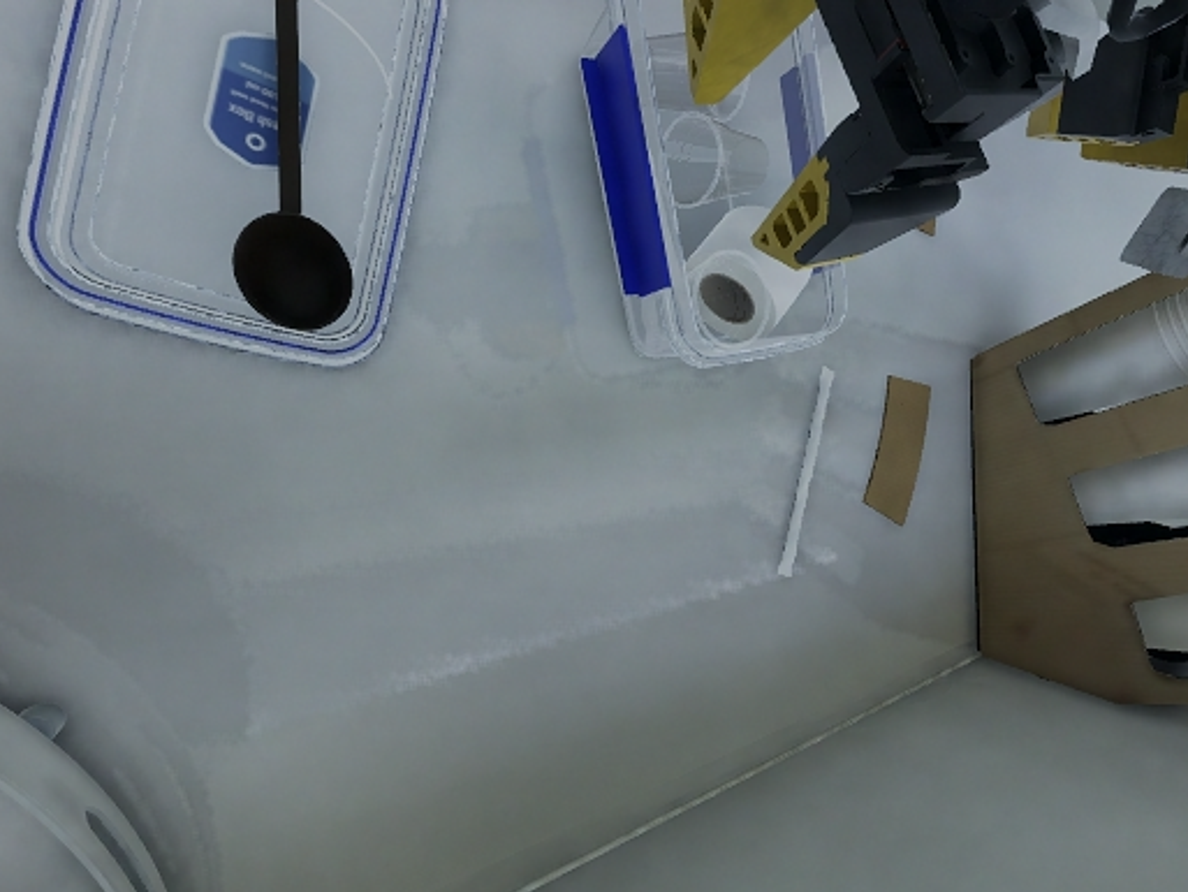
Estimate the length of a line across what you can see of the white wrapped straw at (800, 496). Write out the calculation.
True span: about 15.5 cm
Edge pixels: (784, 574), (828, 368)
Apparent span = sqrt((828 - 784)^2 + (574 - 368)^2) = 211 px
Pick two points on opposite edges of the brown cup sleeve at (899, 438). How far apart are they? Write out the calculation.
True span: about 11.6 cm
Edge pixels: (884, 514), (912, 380)
Apparent span = sqrt((912 - 884)^2 + (514 - 380)^2) = 137 px
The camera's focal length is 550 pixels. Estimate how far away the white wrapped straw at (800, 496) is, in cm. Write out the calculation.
Depth = focal length * true span / apparent span = 550 * 15.5 / 211 = 40.4 cm
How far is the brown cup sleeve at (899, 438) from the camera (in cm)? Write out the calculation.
Depth = focal length * true span / apparent span = 550 * 11.6 / 137 = 46.6 cm
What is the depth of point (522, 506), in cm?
30.2
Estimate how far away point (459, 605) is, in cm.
28.8
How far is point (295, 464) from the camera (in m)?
0.249
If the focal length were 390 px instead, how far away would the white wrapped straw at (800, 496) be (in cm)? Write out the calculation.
Depth = focal length * true span / apparent span = 390 * 15.5 / 211 = 28.6 cm
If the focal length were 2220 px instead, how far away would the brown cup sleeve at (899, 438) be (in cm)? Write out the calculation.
Depth = focal length * true span / apparent span = 2220 * 11.6 / 137 = 188.0 cm
